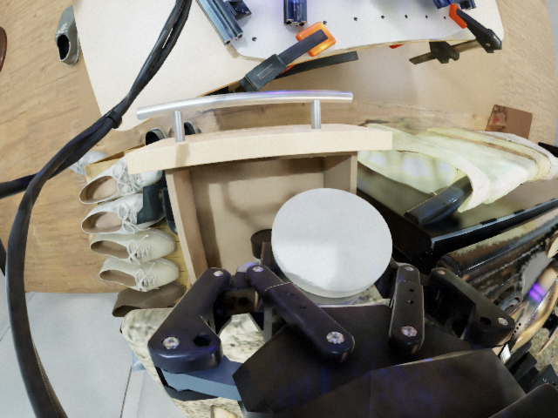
1. What's the camera's distance to the drawer near (233, 182)?
300 millimeters
2. Checking: how far is pixel (341, 360) from my camera right now?
61 millimeters
3. Please give distance of pixel (464, 82) from the drawer near (233, 182).
1512 millimeters
4. I want to know how far pixel (300, 47) is from the yellow towel near (433, 168).
212 millimeters
